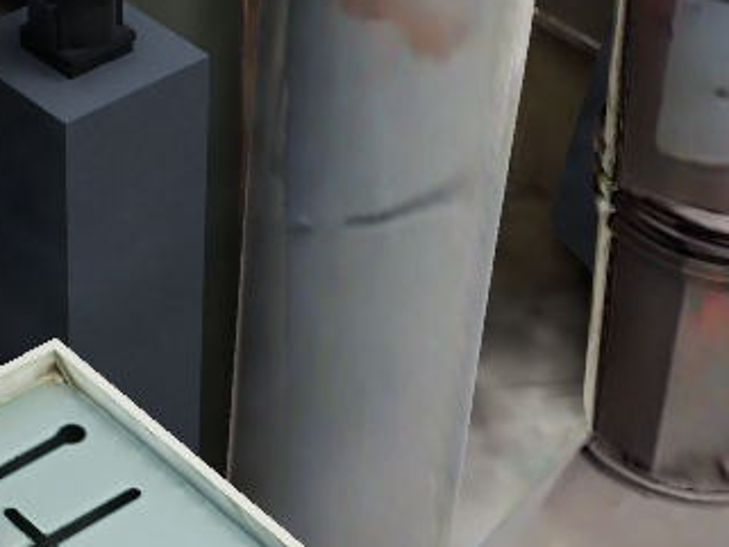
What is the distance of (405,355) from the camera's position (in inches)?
99.79

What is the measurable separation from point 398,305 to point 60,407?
0.83 metres

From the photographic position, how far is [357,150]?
2.39 meters

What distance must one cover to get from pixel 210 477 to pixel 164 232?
1.363 feet

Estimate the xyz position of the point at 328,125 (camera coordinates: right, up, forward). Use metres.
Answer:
(-0.034, 0.137, 2.386)

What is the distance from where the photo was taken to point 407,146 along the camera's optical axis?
239.2cm

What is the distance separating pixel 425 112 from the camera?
2374 mm

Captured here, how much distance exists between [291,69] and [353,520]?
0.53m

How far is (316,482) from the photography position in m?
2.63

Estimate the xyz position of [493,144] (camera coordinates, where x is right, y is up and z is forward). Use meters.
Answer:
(0.123, 0.123, 2.446)

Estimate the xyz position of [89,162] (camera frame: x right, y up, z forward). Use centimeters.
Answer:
(-20.3, 8.2, 189.9)

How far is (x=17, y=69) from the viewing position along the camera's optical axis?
1909 millimetres

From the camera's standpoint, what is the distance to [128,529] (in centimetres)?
161.3

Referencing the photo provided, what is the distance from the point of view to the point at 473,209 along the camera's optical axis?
2475 mm

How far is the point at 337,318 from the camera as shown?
8.207ft
